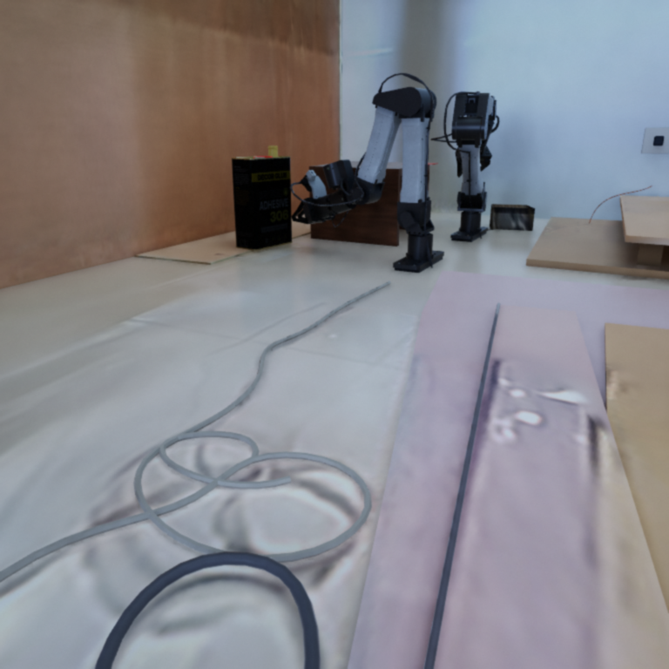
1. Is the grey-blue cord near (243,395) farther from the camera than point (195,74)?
no
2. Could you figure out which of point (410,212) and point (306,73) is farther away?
point (306,73)
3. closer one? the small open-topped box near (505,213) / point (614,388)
point (614,388)
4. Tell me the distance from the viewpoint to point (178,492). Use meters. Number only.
0.56
